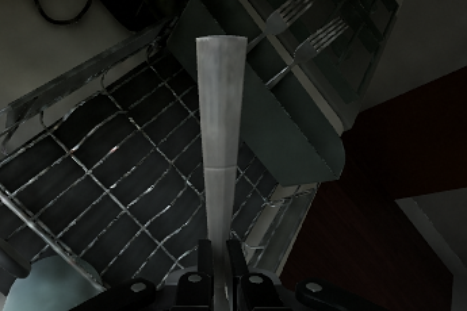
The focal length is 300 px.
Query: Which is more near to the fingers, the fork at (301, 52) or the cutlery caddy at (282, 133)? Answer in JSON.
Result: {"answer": "cutlery caddy"}
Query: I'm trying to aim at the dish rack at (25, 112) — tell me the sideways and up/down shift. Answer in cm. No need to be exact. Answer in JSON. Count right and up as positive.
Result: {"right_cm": -18, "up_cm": 8}
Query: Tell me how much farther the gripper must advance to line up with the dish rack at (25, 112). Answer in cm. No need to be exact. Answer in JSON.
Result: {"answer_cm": 15}
